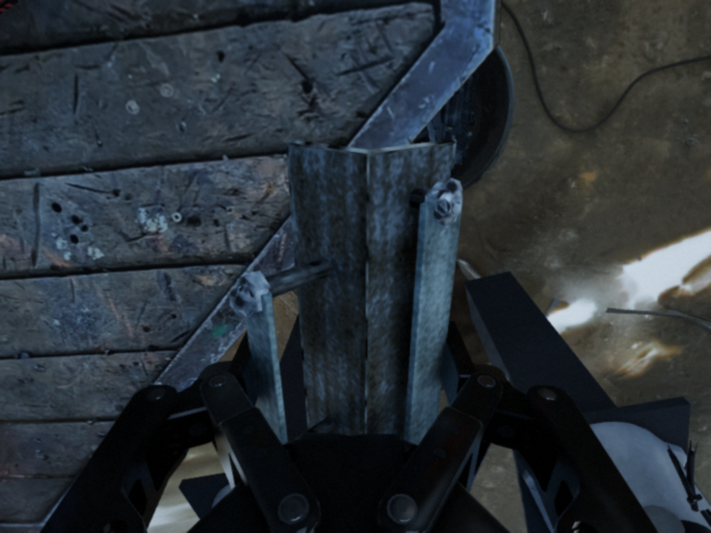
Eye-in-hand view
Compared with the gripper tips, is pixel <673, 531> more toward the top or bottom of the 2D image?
bottom
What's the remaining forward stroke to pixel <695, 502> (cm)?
6.2 cm
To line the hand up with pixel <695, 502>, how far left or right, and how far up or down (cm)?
right: 30.6 cm, then down: 22.8 cm
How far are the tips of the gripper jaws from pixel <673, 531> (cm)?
39.3 cm
